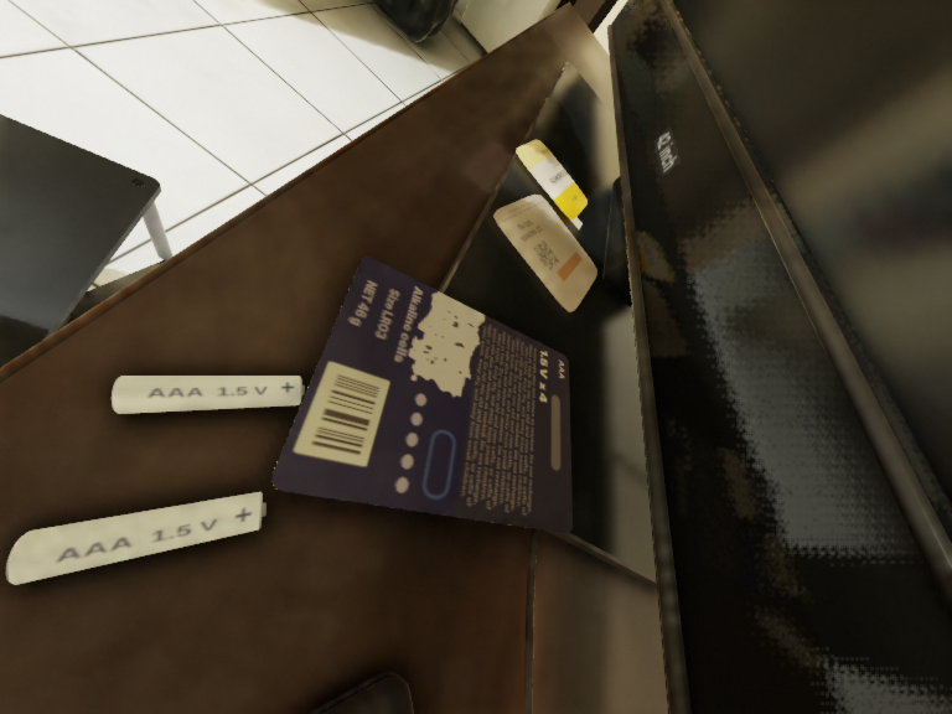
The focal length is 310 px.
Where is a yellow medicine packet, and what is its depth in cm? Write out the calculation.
Pixel: (553, 177)
Endpoints: (525, 143), (580, 211)
Size in pixels = sqrt((580 - 525)^2 + (211 - 143)^2) = 87 px
Actual size ≈ 7.1 cm
Depth = focal length * actual size / size in pixels = 310 * 7.1 / 87 = 25.3 cm
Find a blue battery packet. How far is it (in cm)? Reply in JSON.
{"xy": [431, 417], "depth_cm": 11.3}
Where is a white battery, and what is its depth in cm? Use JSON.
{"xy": [216, 515], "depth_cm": 8.2}
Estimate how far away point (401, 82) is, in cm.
138.4
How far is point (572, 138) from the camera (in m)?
0.328
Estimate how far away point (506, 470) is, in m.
0.123
